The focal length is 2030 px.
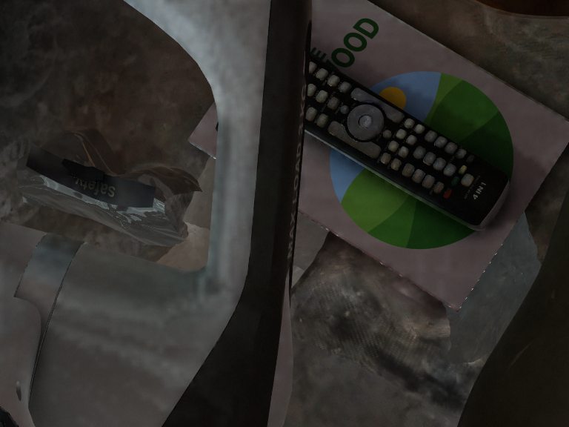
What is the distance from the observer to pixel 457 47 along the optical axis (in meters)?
1.43

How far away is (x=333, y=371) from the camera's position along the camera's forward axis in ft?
4.66

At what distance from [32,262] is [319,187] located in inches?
19.64

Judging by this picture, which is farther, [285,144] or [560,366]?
[560,366]

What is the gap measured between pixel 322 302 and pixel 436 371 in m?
0.10

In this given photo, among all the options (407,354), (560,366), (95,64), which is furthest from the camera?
(95,64)

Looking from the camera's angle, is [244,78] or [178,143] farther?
[178,143]

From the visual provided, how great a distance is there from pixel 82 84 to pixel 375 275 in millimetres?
268

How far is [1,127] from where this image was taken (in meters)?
1.52

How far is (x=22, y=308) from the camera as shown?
3.033ft

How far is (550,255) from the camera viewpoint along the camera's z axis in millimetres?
1320

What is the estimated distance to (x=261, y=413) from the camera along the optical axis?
36.66 inches

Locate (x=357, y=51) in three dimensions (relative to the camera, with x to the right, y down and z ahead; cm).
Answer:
(5.2, -11.5, 143.7)

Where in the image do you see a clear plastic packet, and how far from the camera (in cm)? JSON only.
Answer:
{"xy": [89, 164], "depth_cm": 144.8}

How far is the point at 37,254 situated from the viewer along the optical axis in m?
0.94

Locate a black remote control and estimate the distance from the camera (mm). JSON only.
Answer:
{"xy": [345, 100], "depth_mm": 1405}

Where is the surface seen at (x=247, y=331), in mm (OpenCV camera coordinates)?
(-17, 54, 924)

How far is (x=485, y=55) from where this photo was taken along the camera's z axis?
1.43 m

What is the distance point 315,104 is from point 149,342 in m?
0.51
